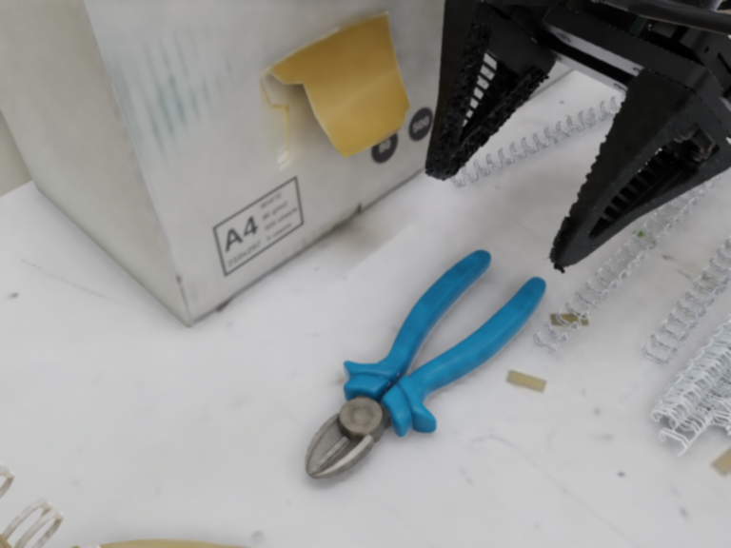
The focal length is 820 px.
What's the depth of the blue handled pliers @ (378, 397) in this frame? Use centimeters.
about 34.9cm
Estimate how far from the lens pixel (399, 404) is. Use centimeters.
about 33.9cm
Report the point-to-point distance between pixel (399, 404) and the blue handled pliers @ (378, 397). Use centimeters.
about 1.3cm
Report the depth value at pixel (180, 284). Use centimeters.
about 38.0cm
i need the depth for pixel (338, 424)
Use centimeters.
about 34.1cm
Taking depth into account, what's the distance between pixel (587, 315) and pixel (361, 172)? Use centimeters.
about 13.8cm
